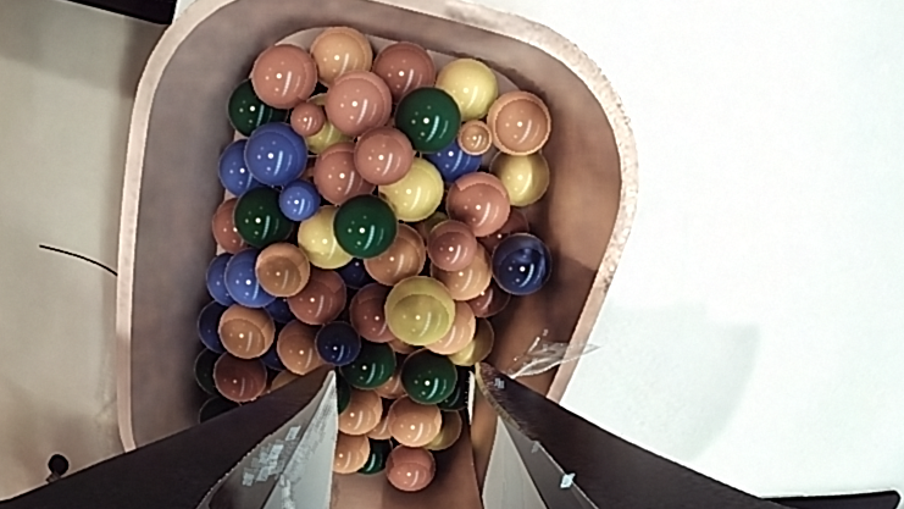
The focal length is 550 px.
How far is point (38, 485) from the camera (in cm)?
121.9
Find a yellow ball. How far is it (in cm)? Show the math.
Position in the image: (414, 309)
Opposite edges: (384, 310), (455, 310)
Size in pixels = 455 - 384 = 71 px
Actual size ≈ 1.8 cm
Distance = focal length * actual size / size in pixels = 550 * 1.8 / 71 = 13.9 cm
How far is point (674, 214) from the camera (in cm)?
17.2
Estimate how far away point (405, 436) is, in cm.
15.9
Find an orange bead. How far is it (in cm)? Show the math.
Position in the image: (276, 278)
Opposite edges: (282, 241), (282, 296)
Size in pixels = 296 - 241 = 55 px
Actual size ≈ 1.4 cm
Distance = focal length * actual size / size in pixels = 550 * 1.4 / 55 = 14.0 cm
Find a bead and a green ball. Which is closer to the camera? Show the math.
Bead: pixel (389, 162), depth ≈ 12.8 cm
Green ball: pixel (425, 366), depth ≈ 15.5 cm
Depths: 12.8 < 15.5
Closer: bead
